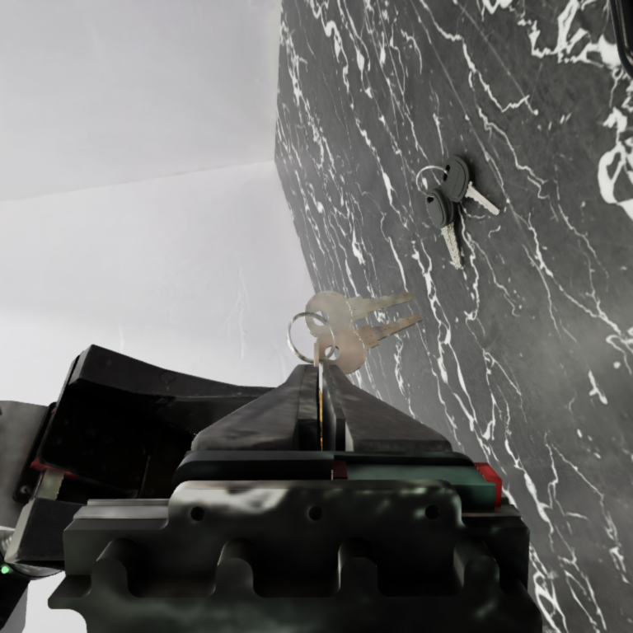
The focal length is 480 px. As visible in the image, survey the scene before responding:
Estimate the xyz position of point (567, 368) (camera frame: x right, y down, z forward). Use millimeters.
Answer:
(128, 27, 243)

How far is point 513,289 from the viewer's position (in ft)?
0.89

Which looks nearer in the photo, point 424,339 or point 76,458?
point 76,458

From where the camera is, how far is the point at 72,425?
229 millimetres

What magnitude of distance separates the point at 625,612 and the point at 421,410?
0.733 ft

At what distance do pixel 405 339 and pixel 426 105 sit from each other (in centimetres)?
20.7

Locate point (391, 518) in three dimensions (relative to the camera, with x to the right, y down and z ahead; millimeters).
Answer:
(13, 34, 80)

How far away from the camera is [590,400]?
23.2 cm

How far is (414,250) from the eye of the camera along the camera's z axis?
1.273 ft

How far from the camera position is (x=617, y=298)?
8.02 inches

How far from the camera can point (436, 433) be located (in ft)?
0.34

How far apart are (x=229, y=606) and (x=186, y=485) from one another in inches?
0.78

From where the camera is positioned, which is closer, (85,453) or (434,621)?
(434,621)

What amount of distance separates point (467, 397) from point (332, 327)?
0.21 meters

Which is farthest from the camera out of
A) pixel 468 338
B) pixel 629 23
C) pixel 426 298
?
pixel 426 298

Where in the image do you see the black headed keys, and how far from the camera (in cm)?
(459, 175), 28.9 cm

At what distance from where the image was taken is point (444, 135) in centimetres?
30.7

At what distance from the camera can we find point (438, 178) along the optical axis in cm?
32.5
